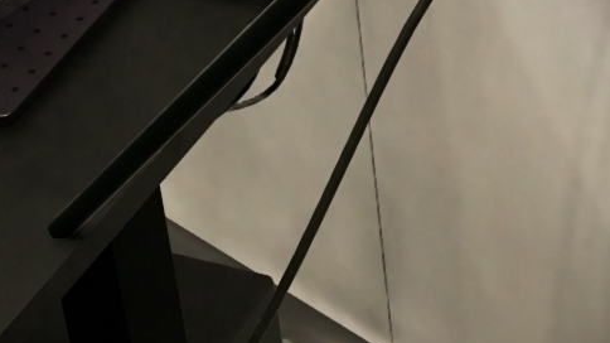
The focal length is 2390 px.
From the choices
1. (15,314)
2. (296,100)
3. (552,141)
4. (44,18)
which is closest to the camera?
(15,314)

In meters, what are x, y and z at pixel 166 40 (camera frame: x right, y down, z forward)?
(-0.110, -0.104, 1.911)

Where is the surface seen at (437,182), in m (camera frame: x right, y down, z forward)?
(0.129, 0.010, 2.328)

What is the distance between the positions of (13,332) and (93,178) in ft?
0.541

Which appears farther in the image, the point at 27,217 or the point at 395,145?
the point at 395,145

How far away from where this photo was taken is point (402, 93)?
229.9cm

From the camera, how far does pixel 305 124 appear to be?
2.458 m

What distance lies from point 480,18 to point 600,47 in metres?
0.146

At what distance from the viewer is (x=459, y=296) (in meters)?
2.400

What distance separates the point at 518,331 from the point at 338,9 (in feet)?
1.188

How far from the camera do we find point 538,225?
223.6 cm

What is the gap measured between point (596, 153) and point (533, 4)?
0.481 feet

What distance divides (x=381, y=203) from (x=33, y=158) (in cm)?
68.3

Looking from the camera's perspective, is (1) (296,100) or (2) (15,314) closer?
(2) (15,314)

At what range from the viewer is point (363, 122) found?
6.046 feet

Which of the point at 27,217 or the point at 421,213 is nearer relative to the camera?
the point at 27,217

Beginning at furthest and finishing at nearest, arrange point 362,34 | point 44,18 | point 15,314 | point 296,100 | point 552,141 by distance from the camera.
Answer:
point 296,100 → point 362,34 → point 552,141 → point 44,18 → point 15,314

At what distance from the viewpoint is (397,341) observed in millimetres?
2533

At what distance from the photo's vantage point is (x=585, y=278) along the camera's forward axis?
2.221 meters

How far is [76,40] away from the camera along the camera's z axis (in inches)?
74.94

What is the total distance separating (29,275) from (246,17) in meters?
0.341

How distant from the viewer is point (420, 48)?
2240 millimetres

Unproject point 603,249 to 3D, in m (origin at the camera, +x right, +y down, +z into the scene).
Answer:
(0.272, 0.071, 2.178)
